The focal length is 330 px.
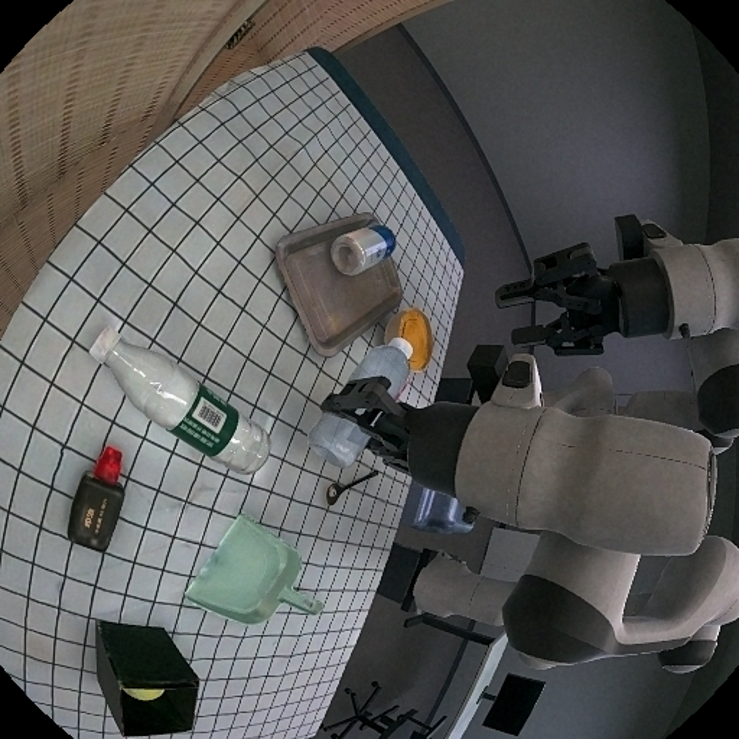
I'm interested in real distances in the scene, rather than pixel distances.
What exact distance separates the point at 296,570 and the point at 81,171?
666mm

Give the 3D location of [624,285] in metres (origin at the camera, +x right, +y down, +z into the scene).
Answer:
(0.222, -0.073, 0.217)

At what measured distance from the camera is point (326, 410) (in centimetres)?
32.5

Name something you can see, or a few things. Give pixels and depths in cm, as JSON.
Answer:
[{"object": "black box", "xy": [139, 644], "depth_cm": 19.7}, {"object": "green dustpan", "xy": [257, 585], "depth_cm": 36.4}, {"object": "metal tray", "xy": [319, 302], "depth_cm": 46.6}, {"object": "dark small bottle", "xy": [90, 513], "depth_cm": 20.4}, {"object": "translucent bottle", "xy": [341, 438], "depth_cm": 30.5}]

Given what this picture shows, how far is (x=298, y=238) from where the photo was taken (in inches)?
16.49

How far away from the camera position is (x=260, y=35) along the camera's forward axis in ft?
1.83

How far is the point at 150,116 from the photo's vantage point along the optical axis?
0.940 feet

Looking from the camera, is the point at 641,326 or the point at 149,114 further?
the point at 149,114

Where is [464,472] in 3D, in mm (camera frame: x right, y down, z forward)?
(61, 67, 198)

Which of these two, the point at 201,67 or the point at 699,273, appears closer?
the point at 699,273

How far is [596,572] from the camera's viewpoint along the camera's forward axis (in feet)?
0.52

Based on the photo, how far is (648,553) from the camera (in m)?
0.12

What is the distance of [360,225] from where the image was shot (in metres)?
0.53

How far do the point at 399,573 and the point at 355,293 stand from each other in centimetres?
65.2

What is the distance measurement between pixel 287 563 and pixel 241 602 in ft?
0.30

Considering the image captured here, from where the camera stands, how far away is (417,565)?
2.255 ft

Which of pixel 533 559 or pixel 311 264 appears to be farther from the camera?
pixel 311 264

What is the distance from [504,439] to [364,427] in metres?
0.13
